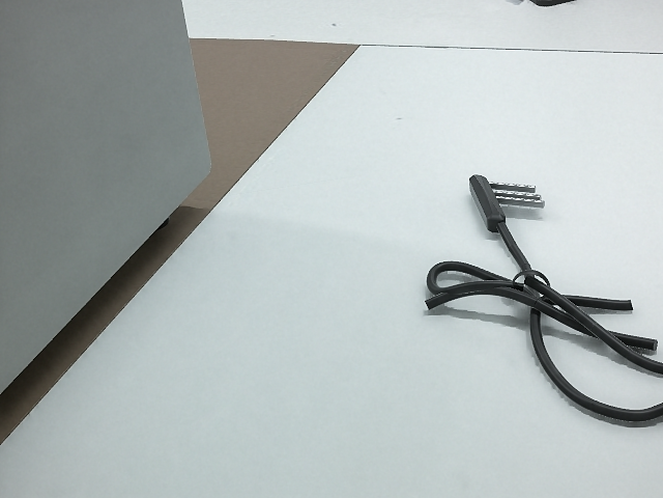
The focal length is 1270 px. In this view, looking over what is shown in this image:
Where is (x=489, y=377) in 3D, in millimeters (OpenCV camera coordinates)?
(73, 59, 590)

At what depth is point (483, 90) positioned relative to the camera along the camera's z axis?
0.86 meters

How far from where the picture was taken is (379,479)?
0.54 m

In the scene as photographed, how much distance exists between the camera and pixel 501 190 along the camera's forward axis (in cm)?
74.1

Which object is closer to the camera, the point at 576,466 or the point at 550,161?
the point at 576,466

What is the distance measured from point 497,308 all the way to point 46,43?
0.25 m

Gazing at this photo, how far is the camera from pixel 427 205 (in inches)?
28.96

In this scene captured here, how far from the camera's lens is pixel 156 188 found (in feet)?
2.27

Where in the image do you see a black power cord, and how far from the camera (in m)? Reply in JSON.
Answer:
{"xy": [613, 410], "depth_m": 0.550}

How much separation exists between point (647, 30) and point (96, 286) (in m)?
0.48

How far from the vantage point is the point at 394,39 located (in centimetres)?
96.1

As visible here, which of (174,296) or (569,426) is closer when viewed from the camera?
(569,426)

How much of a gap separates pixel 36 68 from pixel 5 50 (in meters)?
0.02

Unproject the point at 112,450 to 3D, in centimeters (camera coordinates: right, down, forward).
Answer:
(-9.9, 9.1, 57.5)

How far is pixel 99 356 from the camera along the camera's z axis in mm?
641

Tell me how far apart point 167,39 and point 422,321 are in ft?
0.68

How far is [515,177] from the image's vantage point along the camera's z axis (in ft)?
2.47

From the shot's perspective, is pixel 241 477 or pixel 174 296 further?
pixel 174 296
